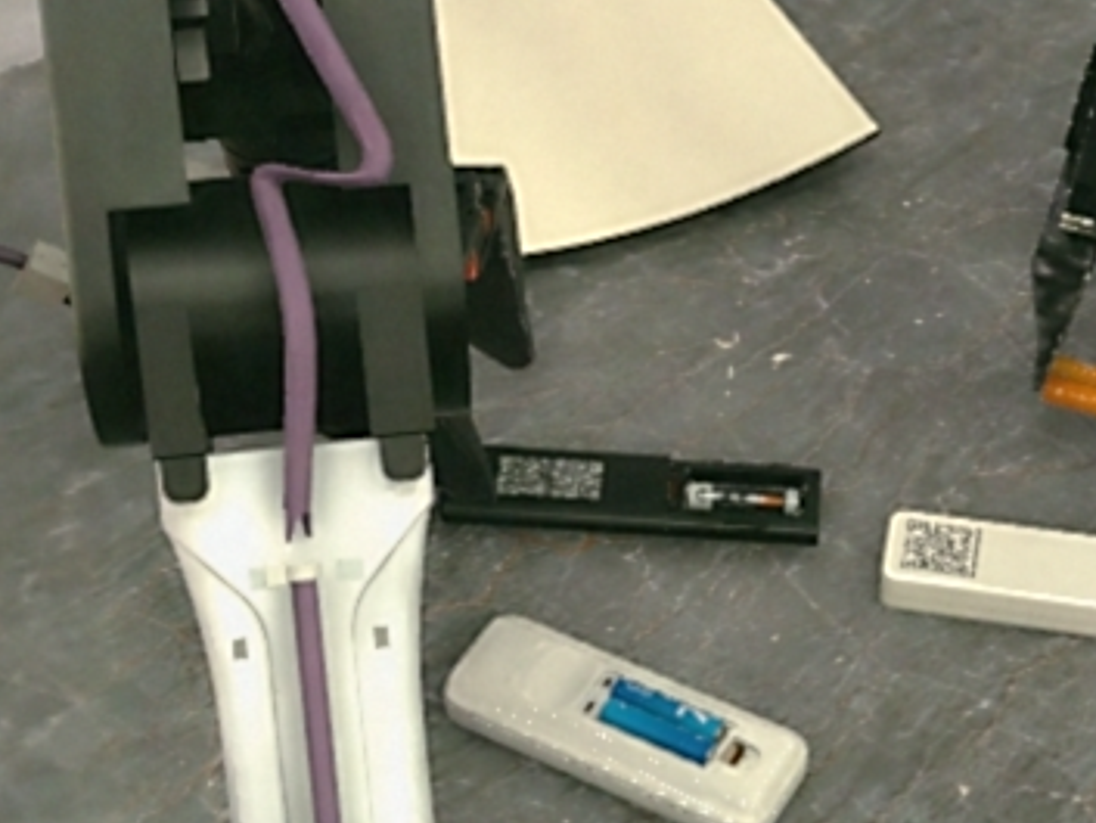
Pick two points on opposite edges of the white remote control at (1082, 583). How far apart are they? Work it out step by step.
Real size ≈ 3.8 cm
Edge pixels: (1076, 633), (1089, 538)
Size in pixels = √((1089 − 1076)² + (633 − 538)²) = 96 px
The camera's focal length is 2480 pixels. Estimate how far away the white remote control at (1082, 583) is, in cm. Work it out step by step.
Depth = focal length × real size / size in pixels = 2480 × 3.8 / 96 = 98.2 cm
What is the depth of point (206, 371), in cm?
57.7
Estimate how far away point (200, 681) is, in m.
0.94
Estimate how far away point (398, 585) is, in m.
0.59
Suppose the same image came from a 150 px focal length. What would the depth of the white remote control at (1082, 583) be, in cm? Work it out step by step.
Depth = focal length × real size / size in pixels = 150 × 3.8 / 96 = 5.9 cm
